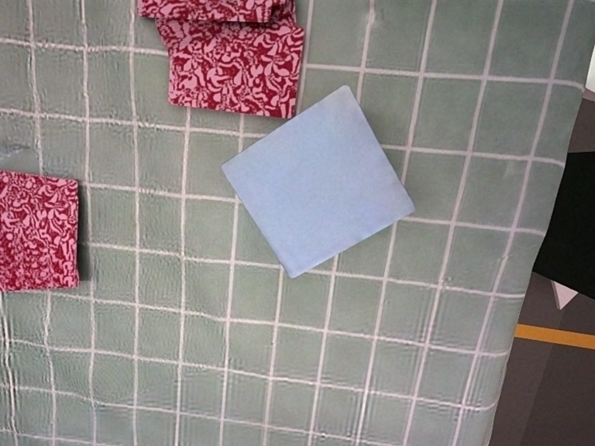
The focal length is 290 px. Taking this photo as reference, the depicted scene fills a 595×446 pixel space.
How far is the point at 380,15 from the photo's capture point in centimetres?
18.9

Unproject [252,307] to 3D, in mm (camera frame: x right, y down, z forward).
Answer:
(-36, 66, 228)

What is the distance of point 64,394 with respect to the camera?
0.250 metres

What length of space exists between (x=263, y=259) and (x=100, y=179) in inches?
5.38

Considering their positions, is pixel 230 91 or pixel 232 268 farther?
pixel 232 268

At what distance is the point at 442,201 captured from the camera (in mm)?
207

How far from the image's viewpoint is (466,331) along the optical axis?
0.739 ft

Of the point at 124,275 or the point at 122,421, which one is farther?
the point at 122,421

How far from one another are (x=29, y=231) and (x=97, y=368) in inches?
4.93

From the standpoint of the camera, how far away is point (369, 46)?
19.2 cm

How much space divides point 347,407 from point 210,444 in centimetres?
12.5

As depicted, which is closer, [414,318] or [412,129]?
[412,129]

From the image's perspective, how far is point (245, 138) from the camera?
0.673 ft

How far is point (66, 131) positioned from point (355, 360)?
28.0cm

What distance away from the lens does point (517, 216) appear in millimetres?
204

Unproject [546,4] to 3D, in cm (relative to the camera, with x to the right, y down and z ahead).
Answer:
(14.7, -13.0, 18.2)

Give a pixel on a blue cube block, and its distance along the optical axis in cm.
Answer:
(318, 193), 14.2 cm

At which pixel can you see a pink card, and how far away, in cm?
(30, 228), 21.3 cm

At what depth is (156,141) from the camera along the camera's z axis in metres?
0.202
